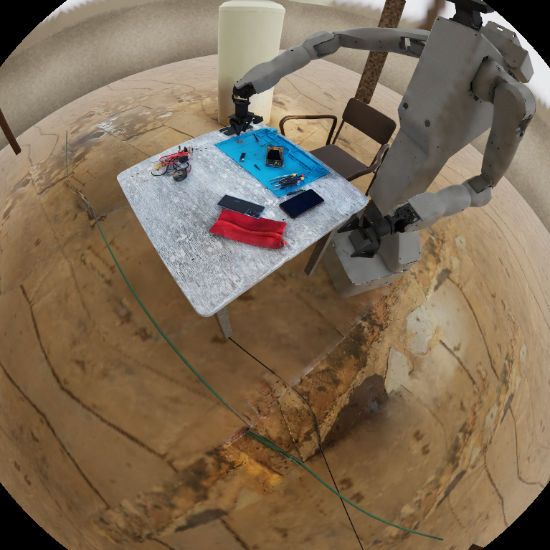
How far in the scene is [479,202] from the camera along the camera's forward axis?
62.6 centimetres

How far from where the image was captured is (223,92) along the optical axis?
1.856 m

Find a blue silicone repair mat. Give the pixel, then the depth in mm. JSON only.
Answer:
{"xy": [313, 172], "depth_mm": 946}

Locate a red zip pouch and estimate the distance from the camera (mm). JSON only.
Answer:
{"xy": [229, 228], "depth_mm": 739}

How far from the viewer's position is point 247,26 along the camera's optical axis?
1194mm

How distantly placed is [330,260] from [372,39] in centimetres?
118.5

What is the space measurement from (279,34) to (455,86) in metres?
1.983

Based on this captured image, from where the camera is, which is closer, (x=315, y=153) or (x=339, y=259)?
(x=339, y=259)

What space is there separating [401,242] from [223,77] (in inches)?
85.37

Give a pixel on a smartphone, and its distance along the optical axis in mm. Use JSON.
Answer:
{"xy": [308, 198], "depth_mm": 856}

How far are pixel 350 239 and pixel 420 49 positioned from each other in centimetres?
108.2

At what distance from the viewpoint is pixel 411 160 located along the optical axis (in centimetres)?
73.3

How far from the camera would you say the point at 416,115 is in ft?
1.878

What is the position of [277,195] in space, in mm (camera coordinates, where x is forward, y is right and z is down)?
(849, 8, -296)

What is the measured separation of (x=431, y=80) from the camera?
0.451 m

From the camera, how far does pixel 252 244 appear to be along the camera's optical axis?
2.419ft

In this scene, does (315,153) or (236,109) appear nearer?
(236,109)

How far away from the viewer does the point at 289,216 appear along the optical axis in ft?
2.652

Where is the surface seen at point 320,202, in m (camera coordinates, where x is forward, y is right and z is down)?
(0.853, 0.170, -0.272)

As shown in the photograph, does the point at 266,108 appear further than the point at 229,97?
Yes

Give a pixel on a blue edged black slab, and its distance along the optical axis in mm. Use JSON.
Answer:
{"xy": [241, 206], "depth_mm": 802}
